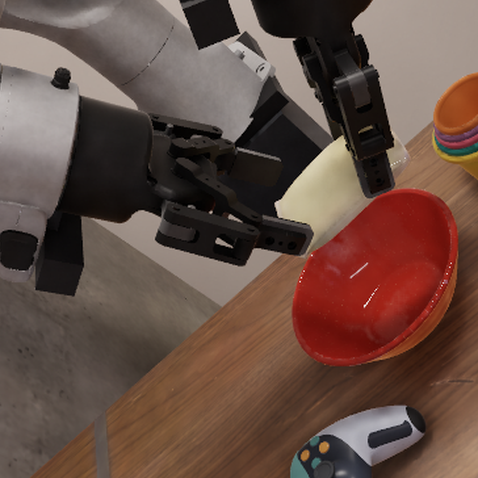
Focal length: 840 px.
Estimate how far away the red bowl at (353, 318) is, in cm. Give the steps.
Actual size ≈ 15.9 cm
Opposite edges: (303, 350), (455, 220)
Size in the image = √((455 - 303)² + (350 - 220)²) = 200 px
Depth = focal length · actual size / size in the image = 840 · 15.9 / 200 = 66.8 cm
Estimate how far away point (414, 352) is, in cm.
67.4
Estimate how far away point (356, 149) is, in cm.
51.1
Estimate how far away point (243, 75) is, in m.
1.041
